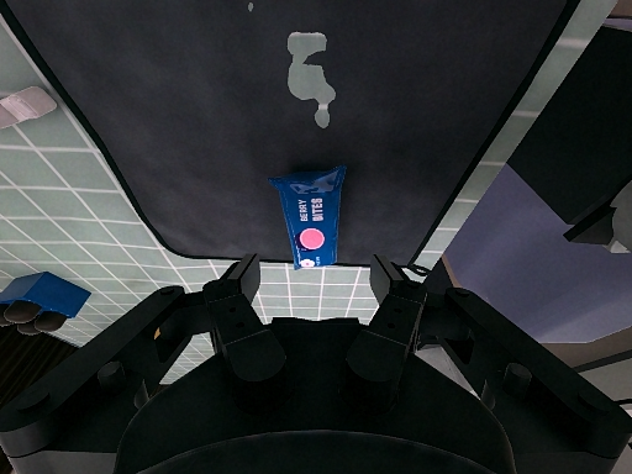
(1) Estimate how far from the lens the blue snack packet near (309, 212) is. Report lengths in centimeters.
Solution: 18.8 centimetres
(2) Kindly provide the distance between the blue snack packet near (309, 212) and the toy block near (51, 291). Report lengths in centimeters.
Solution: 37.1 centimetres
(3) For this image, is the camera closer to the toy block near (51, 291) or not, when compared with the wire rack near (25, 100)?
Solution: nope
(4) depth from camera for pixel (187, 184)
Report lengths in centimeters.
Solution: 20.7 centimetres
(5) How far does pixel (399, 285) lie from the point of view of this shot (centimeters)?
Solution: 10.5 centimetres
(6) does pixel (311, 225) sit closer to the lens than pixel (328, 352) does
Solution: nope
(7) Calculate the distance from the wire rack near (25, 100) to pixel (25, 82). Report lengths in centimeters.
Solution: 2.2 centimetres
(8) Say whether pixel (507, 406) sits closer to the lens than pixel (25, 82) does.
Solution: yep
